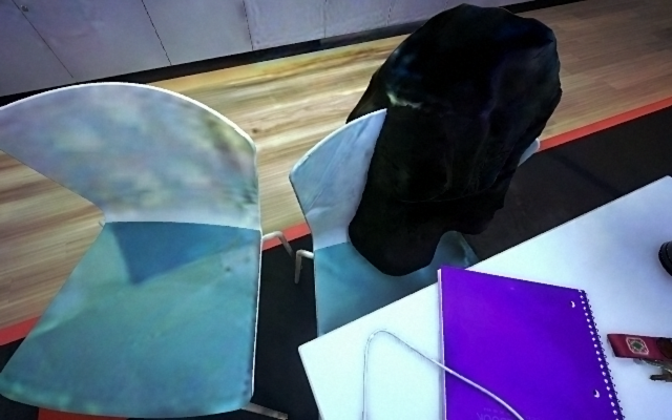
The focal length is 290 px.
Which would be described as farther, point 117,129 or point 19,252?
point 19,252

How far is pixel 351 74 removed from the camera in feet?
6.270

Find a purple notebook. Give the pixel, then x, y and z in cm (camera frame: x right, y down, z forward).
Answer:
(536, 369), at (24.4, 19.4, 35.6)

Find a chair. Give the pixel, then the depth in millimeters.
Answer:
(164, 329), 605 millimeters

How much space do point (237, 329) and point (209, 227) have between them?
274 millimetres

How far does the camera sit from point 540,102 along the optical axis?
1.511 feet

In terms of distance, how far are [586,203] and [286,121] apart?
1.600 meters

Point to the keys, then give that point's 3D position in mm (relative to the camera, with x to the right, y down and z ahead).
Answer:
[660,348], at (423, 180, 379)

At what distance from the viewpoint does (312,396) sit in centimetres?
95.8

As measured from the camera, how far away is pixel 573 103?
1859 millimetres

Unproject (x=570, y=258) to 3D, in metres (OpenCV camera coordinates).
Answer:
(0.364, 0.076, 0.452)

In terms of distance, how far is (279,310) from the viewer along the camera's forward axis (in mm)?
1098

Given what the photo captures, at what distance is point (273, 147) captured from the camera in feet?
5.033

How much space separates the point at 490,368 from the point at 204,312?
0.546m

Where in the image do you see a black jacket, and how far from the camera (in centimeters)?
(483, 59), 40.5 centimeters

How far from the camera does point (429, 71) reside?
0.445 m

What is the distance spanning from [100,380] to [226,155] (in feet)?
1.593

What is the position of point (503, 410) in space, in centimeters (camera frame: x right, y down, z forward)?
(19.0, 22.7, 33.1)

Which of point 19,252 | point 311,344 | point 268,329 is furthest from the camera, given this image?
point 19,252

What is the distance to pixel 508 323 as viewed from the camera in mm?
383

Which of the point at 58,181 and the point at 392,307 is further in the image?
the point at 58,181
